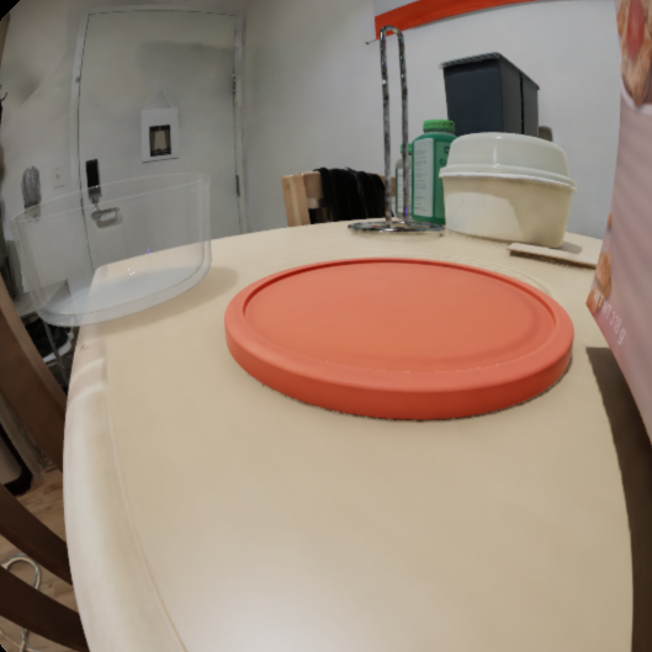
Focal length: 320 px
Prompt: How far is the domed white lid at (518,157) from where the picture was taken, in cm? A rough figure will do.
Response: About 30 cm

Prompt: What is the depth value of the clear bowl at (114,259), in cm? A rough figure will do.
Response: About 14 cm

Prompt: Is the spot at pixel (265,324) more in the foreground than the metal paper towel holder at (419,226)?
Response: Yes

